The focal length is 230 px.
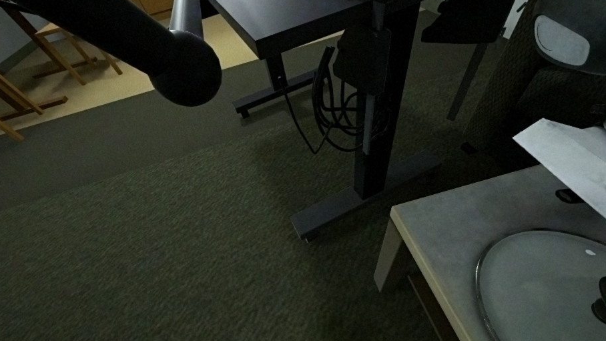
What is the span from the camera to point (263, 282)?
808 mm

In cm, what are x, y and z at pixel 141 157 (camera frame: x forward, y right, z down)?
(137.3, -96.6, -7.8)

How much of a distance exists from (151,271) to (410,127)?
132.8 centimetres

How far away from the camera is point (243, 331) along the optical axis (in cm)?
71.9

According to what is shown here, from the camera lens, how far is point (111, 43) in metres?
0.117

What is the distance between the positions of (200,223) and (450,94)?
144.5 centimetres

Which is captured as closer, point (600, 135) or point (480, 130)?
point (600, 135)

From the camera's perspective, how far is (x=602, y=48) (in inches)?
8.54

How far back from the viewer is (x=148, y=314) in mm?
791

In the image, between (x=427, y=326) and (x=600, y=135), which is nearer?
(x=600, y=135)

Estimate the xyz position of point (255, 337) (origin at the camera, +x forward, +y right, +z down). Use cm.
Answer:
(70.4, -14.7, 51.7)

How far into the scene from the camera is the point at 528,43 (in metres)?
0.701

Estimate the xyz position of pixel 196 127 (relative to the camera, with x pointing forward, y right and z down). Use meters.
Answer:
(1.483, -0.684, -0.270)

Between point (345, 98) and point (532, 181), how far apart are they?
1.126 meters

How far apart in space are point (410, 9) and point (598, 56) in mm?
287

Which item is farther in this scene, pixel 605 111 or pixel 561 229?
pixel 561 229

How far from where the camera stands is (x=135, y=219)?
3.519 ft

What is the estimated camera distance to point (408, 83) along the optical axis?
1.443 meters

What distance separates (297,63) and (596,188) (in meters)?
1.835

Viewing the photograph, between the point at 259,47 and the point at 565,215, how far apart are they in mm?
519

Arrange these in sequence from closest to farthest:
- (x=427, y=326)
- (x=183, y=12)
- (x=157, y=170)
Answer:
(x=183, y=12) → (x=427, y=326) → (x=157, y=170)

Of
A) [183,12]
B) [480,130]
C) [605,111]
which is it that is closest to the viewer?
[183,12]

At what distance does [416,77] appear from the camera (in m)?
1.470
